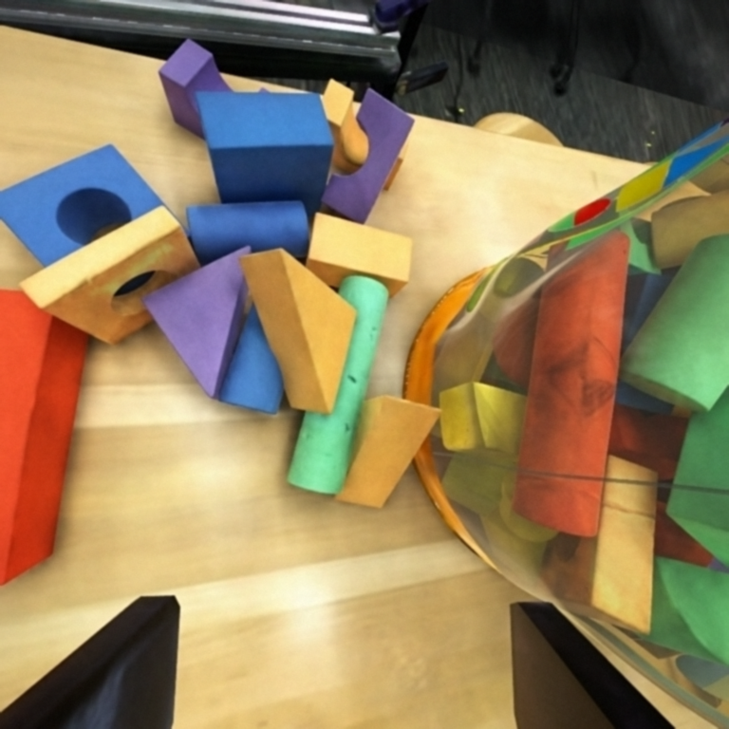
- How long do you think the orange triangle block located at (x=308, y=311) is?
- About 93 millimeters.
- Along the viewing direction, how far away is the orange triangle block located at (x=308, y=311)?
- About 190 millimeters.
- I'm about to grab the orange triangle block located at (x=308, y=311). How wide is it?
- About 63 millimeters.
- Does the green block located at (x=316, y=468) or the pale flat block located at (x=79, y=279) sit farther from the camera?
- The green block.
- At what distance from the camera does the purple block located at (x=218, y=289) appear?
- About 210 millimeters.
